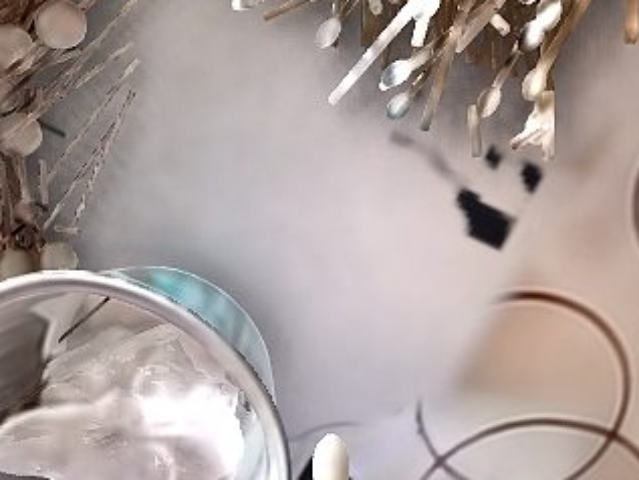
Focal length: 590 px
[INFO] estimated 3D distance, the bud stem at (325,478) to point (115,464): 7.9 centimetres
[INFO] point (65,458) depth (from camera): 13.2 centimetres
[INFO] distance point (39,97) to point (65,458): 8.2 centimetres
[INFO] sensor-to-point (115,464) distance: 13.7 centimetres
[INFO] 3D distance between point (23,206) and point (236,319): 6.2 centimetres
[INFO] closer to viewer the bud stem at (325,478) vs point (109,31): the bud stem at (325,478)
